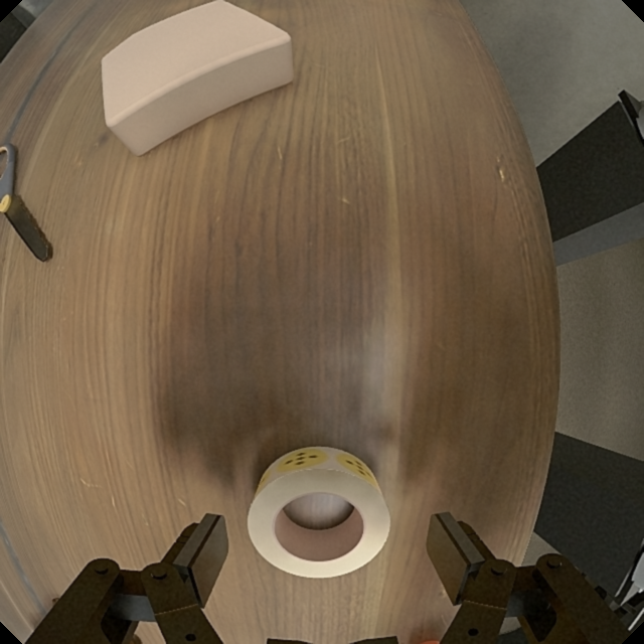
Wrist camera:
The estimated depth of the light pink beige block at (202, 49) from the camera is 0.111 metres.
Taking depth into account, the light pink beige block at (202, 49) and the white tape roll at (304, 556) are 0.268 metres apart.
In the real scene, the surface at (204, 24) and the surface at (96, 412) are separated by 0.247 metres, point to point.
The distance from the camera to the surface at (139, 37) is 0.113 metres.
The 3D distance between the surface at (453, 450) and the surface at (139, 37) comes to 0.327 metres.
